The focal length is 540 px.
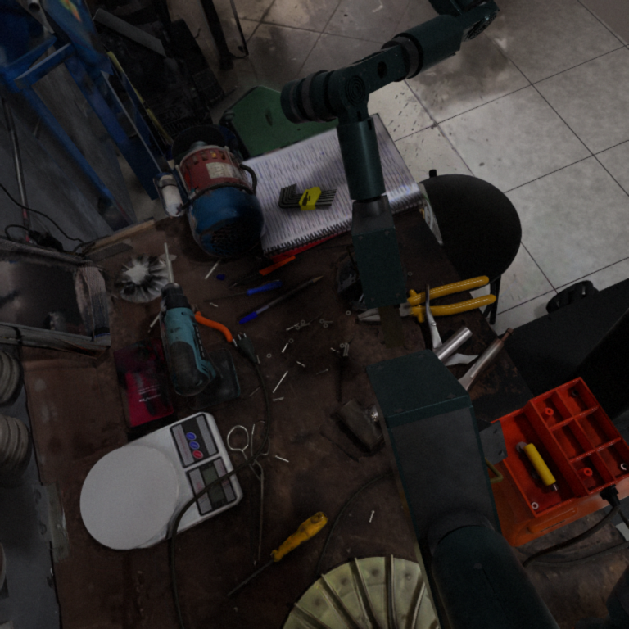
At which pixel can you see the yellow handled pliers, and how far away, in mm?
(460, 309), 819 mm

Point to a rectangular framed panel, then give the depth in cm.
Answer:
[29, 300], 80.6 cm

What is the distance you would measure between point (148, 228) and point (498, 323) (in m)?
1.278

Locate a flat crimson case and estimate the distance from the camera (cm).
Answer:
[134, 378], 84.1 cm

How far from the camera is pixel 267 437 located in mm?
779

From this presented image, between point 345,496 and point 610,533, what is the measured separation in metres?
0.336

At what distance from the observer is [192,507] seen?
2.431ft

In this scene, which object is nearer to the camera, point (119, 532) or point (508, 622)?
point (508, 622)

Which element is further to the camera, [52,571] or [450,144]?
[450,144]

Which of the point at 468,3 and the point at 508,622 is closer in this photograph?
the point at 508,622

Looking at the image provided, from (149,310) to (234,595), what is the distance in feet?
1.501

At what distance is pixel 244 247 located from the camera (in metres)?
0.900

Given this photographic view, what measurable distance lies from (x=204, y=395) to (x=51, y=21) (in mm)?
777

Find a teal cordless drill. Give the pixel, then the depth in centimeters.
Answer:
(201, 386), 68.2 centimeters

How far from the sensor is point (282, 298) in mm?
877

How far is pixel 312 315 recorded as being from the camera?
863 mm

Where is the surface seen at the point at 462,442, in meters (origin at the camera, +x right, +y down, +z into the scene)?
(0.074, 0.064, 0.271)

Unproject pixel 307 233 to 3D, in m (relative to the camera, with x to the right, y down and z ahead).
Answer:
(-0.012, -0.134, 0.897)

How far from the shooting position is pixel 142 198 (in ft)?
7.511

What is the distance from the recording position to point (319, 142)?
97.0cm

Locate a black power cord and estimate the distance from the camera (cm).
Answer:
[246,350], 83.4 cm

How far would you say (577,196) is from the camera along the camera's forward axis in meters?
2.008
